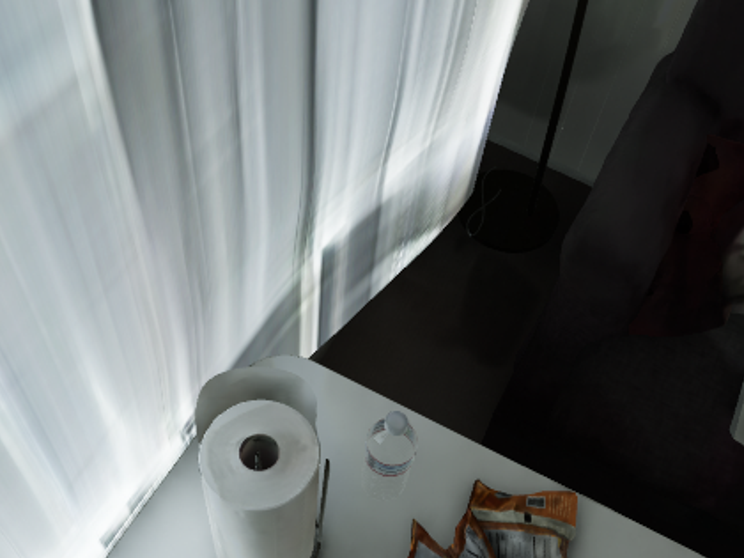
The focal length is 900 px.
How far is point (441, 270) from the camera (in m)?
2.367
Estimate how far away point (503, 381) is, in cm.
220.5
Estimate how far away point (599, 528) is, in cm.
123.1
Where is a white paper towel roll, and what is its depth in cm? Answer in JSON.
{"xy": [255, 553], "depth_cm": 100.2}
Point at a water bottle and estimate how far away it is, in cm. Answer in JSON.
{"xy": [381, 457], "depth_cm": 108.8}
